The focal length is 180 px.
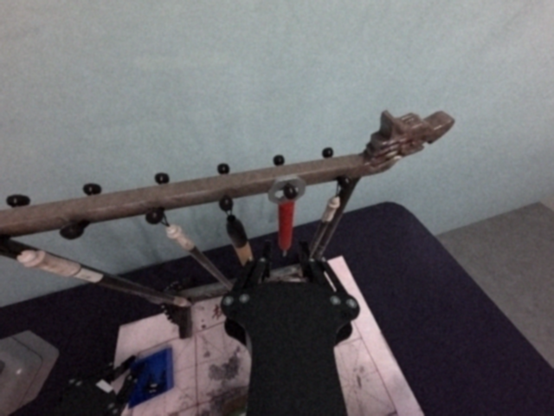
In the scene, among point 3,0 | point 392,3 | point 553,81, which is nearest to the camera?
point 3,0

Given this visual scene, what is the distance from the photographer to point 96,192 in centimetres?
11.5

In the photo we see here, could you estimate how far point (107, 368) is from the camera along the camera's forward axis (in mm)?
284

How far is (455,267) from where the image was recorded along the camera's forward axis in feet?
1.40

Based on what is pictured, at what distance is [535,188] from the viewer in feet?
3.37

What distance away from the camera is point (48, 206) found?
4.01 inches

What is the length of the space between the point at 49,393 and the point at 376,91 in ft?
2.33

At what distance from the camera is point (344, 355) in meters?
0.33

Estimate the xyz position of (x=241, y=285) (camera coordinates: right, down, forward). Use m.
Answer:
(-0.026, 0.057, 0.132)

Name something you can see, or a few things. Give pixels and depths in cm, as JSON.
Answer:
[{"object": "dark wooden brush rack", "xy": [35, 220], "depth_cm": 9.9}, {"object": "thin black brush", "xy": [176, 231], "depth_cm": 12.4}, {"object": "tray", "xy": [160, 359], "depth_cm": 31.9}, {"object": "large thick brush", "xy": [238, 229], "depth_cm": 13.3}]

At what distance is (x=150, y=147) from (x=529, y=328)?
1.84m

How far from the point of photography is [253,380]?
8.2 cm

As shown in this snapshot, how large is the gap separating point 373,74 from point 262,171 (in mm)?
223

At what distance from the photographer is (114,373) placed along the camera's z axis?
28.2cm

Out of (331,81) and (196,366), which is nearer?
(331,81)

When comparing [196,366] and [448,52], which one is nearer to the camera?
[448,52]

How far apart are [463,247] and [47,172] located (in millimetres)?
1882

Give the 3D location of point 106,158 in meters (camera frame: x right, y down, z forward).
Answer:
(-0.201, -0.059, 0.211)
